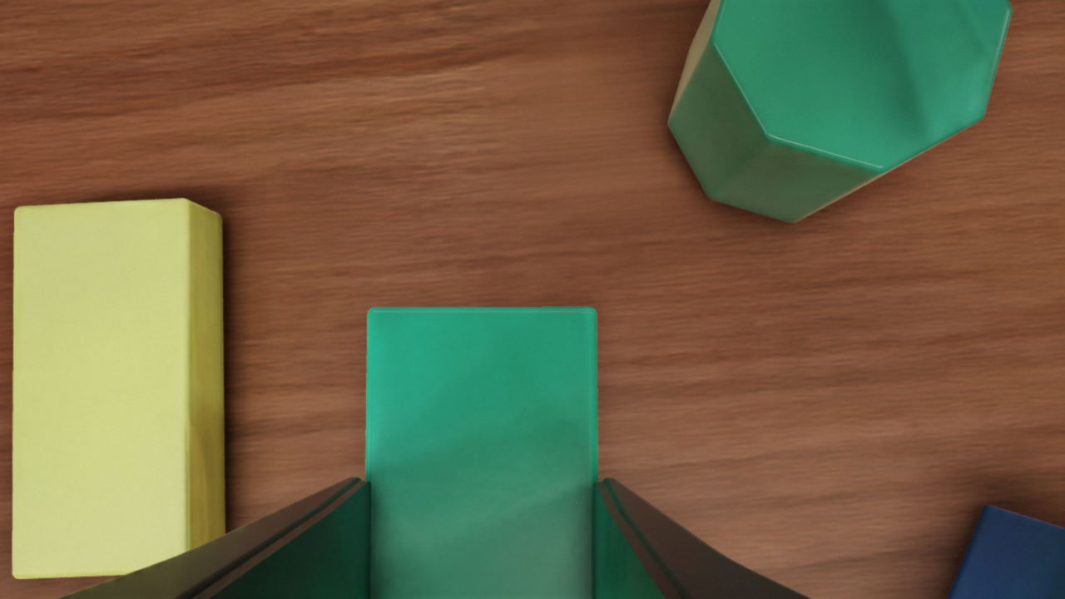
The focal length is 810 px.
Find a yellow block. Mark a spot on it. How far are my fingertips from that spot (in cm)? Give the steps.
Where the fingertips would meet: pixel (475, 504), depth ≈ 9.9 cm
Yellow block: pixel (102, 384), depth ≈ 13.0 cm
Forward = object depth - fingertip depth = 13.0 - 9.9 = 3.1 cm
Right of the fingertips ≈ -6.2 cm
Down from the fingertips ≈ -1.1 cm
Distance = √(forward² + right² + down²) = √(3.1² + (-6.2)² + (-1.1)²) = 7.0 cm
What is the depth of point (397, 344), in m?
0.096
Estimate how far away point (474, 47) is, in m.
0.150
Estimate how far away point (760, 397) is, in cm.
14.4
